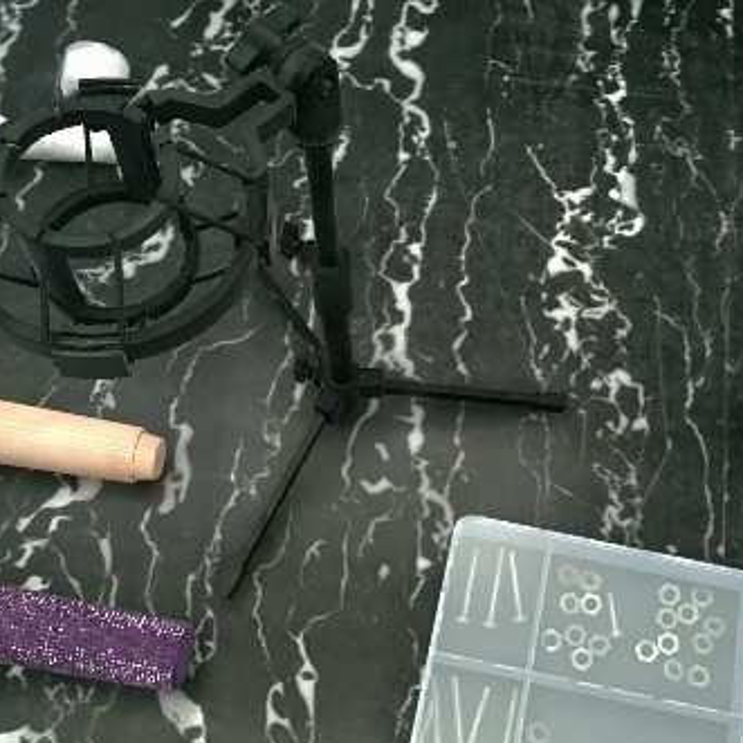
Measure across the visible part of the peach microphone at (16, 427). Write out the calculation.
True size ≈ 3.2 cm
Opposite edges: (10, 464), (21, 404)
Size in pixels = √((21 - 10)² + (464 - 404)²) = 61 px
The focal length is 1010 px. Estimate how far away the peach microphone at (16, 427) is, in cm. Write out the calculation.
Depth = focal length · true size / size in pixels = 1010 · 3.2 / 61 = 53.0 cm
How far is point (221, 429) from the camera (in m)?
0.564
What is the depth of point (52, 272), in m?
0.283
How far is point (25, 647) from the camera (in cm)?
48.0
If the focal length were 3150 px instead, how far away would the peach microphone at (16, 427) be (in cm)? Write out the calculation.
Depth = focal length · true size / size in pixels = 3150 · 3.2 / 61 = 165.2 cm
